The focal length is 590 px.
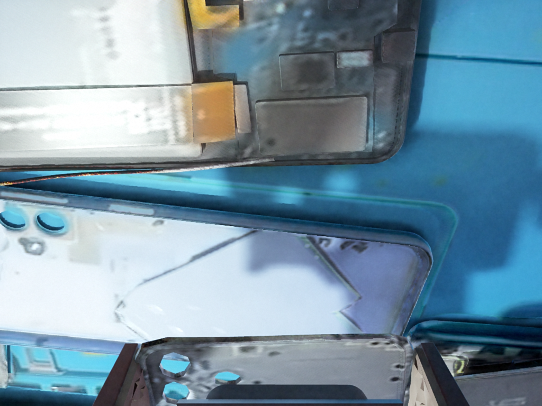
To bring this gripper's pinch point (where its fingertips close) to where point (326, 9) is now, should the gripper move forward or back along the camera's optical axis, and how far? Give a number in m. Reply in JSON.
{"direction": "back", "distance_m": 0.023}

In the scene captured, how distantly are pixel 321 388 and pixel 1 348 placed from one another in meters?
0.193

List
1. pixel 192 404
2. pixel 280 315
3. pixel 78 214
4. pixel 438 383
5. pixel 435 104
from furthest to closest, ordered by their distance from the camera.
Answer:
pixel 280 315, pixel 78 214, pixel 435 104, pixel 438 383, pixel 192 404

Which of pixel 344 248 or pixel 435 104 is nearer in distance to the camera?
pixel 435 104

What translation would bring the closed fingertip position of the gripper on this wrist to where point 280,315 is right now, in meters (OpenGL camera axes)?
(0.001, 0.007, -0.059)

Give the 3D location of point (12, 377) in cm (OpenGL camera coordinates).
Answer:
(-11.1, -7.5, -25.5)

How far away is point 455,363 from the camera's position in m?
0.221

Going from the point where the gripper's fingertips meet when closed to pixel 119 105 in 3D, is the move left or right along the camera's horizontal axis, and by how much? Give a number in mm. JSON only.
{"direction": "left", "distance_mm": 42}

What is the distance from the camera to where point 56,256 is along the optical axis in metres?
0.205

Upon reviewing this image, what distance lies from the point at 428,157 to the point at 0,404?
8.74 inches

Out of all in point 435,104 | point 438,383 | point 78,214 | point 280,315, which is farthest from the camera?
point 280,315

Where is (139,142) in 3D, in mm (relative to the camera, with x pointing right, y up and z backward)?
(-36, 17, -164)

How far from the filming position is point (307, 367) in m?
0.158

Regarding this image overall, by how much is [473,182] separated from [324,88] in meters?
0.061

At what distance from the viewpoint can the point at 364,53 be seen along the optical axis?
0.481 ft

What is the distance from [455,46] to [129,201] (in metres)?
0.106

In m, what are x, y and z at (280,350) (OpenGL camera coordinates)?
(0.002, -0.038, -0.152)

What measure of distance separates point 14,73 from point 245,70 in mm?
59

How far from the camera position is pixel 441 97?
16.4cm

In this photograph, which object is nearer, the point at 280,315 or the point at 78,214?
the point at 78,214

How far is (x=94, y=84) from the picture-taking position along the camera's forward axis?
154 mm

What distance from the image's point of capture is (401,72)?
0.499 feet

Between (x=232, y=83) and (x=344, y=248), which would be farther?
(x=344, y=248)

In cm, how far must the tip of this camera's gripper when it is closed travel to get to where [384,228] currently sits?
6.3

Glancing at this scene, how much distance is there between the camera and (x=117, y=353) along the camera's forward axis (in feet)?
0.757

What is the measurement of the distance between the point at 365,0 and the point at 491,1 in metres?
0.033

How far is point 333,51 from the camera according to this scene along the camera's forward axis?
0.147 meters
